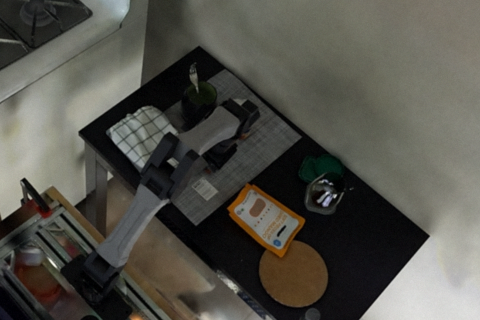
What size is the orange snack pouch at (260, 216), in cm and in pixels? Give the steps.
True span: about 18.5 cm
Edge pixels: (235, 199), (292, 238)
Span in the image = sqrt((292 - 235)^2 + (238 - 199)^2) = 69 px
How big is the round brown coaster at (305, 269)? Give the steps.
True span: about 18.2 cm
Edge pixels: (262, 285), (325, 264)
Span in the image = sqrt((325 - 262)^2 + (285 - 264)^2) = 66 px
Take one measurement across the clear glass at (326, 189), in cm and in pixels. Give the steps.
True span: about 11.0 cm
Edge pixels: (317, 208), (335, 172)
Span in the image = sqrt((335 - 317)^2 + (208 - 172)^2) = 40 px
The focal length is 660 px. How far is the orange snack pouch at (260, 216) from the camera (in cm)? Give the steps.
Distance from the camera = focal length * true span / span in the image = 660 * 18.5 / 69 = 177.0 cm
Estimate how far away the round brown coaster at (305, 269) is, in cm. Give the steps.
Distance from the camera = focal length * true span / span in the image = 660 * 18.2 / 66 = 182.0 cm
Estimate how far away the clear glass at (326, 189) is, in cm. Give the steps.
Distance from the camera = focal length * true span / span in the image = 660 * 11.0 / 40 = 181.5 cm
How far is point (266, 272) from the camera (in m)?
1.697
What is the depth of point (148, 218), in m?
1.465
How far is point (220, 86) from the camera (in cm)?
201.0
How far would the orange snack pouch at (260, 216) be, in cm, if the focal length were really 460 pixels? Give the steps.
Distance from the camera = focal length * true span / span in the image = 460 * 18.5 / 69 = 123.3 cm
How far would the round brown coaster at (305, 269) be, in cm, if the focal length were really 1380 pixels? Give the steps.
Distance from the camera = focal length * true span / span in the image = 1380 * 18.2 / 66 = 380.5 cm
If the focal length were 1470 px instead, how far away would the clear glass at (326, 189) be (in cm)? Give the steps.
Distance from the camera = focal length * true span / span in the image = 1470 * 11.0 / 40 = 404.2 cm
